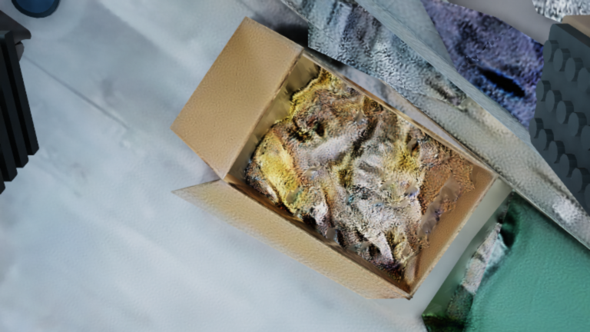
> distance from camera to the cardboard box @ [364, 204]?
That's 1.085 meters.
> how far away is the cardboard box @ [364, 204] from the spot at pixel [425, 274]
Looks like 0.172 meters.
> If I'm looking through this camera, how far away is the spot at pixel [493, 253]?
Looks like 1.158 meters.
